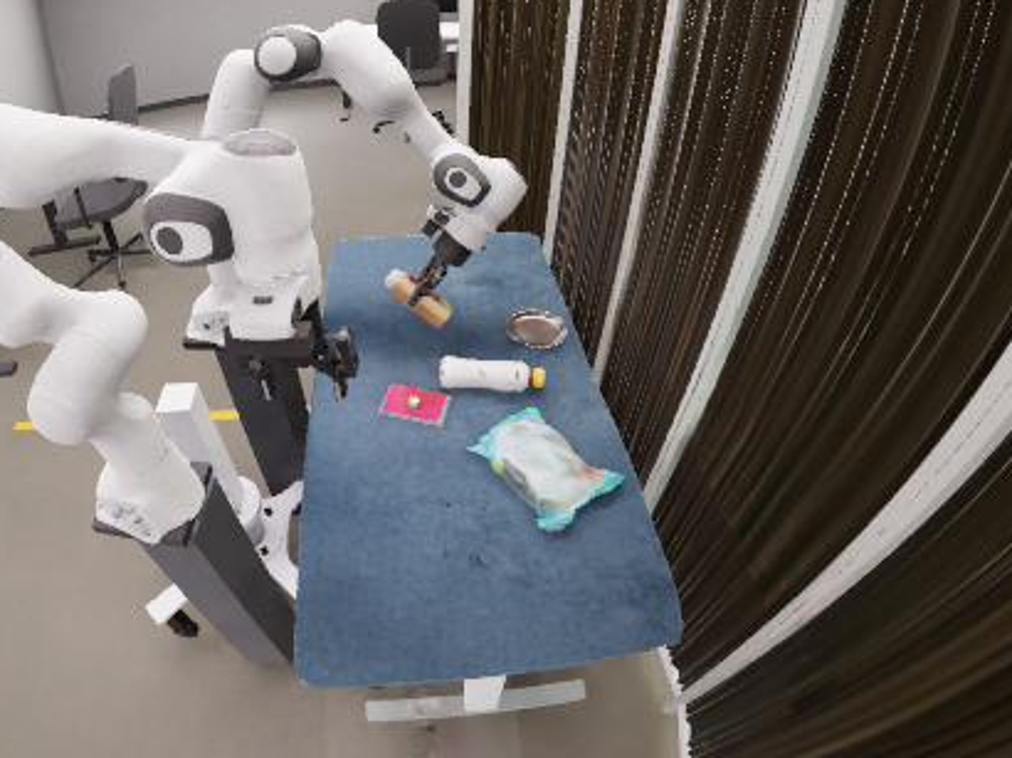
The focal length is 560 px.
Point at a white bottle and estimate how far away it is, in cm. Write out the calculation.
Location: (465, 371)
Opposite edges: (439, 371), (532, 377)
Apparent size = √((532 − 439)² + (377 − 371)²) = 93 px
Physical size ≈ 18.4 cm
Depth = focal length × physical size ÷ apparent size = 560 × 18.4 ÷ 93 = 110.8 cm
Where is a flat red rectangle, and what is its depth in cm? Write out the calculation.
Location: (433, 411)
Opposite edges: (385, 399), (446, 411)
Apparent size = √((446 − 385)² + (411 − 399)²) = 62 px
Physical size ≈ 12.6 cm
Depth = focal length × physical size ÷ apparent size = 560 × 12.6 ÷ 62 = 113.8 cm
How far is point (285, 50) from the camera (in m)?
0.78
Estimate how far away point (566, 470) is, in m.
0.96
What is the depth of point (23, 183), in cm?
41.6
